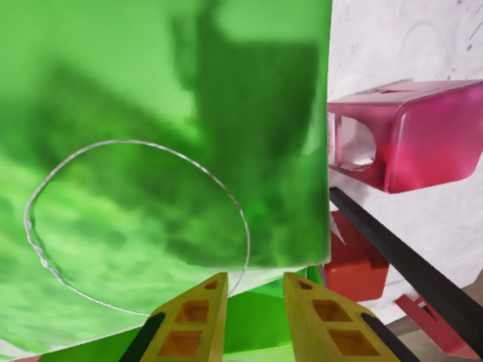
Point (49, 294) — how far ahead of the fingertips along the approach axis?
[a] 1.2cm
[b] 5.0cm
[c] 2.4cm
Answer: [c] 2.4cm
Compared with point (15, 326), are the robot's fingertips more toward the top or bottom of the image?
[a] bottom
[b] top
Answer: [b] top
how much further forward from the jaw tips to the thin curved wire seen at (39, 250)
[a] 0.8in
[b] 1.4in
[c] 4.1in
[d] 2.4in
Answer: [a] 0.8in
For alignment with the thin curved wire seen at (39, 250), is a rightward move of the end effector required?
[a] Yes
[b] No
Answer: [b] No
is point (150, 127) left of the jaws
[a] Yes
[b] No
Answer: [a] Yes
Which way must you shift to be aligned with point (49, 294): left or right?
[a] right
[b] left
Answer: [b] left
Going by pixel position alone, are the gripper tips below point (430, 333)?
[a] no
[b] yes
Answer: [a] no
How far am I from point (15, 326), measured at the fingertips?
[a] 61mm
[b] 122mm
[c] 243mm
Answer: [c] 243mm
